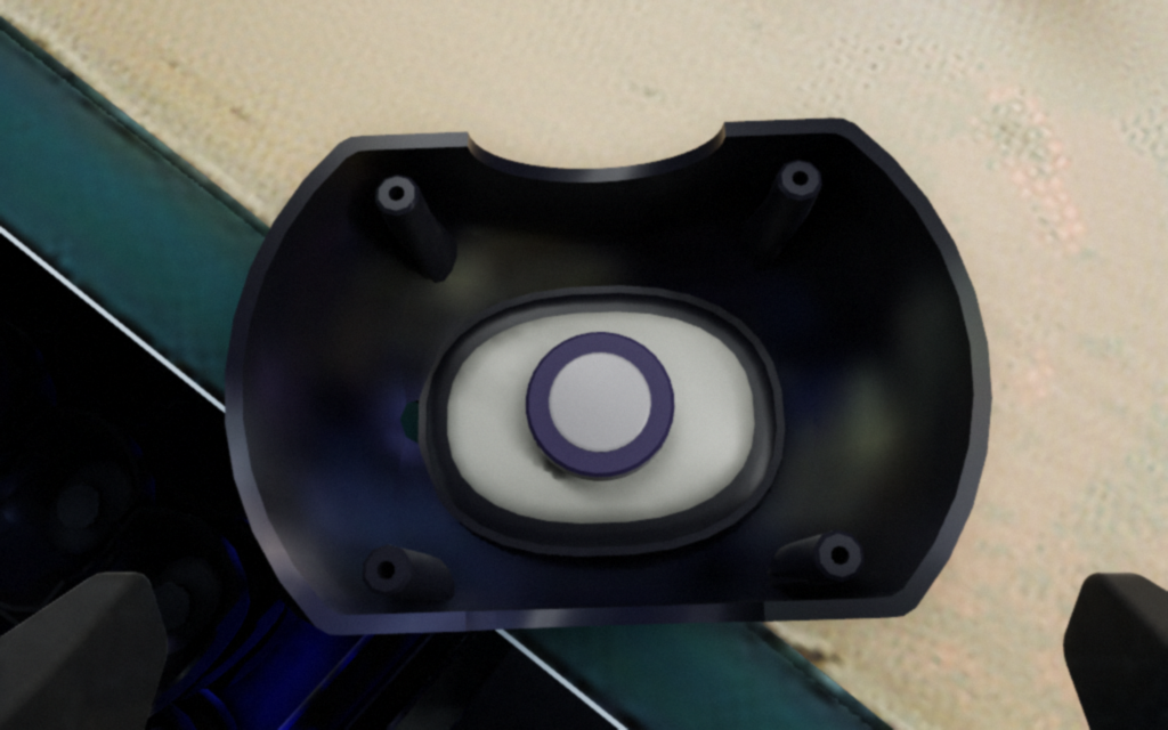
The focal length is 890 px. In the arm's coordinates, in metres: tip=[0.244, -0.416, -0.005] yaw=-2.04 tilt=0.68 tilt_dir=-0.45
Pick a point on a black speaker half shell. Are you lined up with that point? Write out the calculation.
Black speaker half shell: at (724, 347)
Spot straight below the gripper: (610, 584)
Offset right in the picture ~ 0.017 m
Offset up in the picture ~ 0.035 m
Picture right, in the arm's axes = (cos(yaw), sin(yaw)) = (cos(-2.04), sin(-2.04)) = (-0.452, -0.892)
Picture up, in the arm's axes = (-sin(yaw), cos(yaw)) = (0.892, -0.452)
Move = offset right * picture right + offset up * picture up = 0.017 * (-0.452, -0.892) + 0.035 * (0.892, -0.452) = (0.024, -0.031) m
Goal = tip + move = (0.244, -0.416) + (0.024, -0.031) = (0.268, -0.447) m
Length of the move = sqrt(0.024**2 + (-0.031)**2) = 0.039 m
Lined up (within 0.02 m)? 0.039 >= 0.02, so no
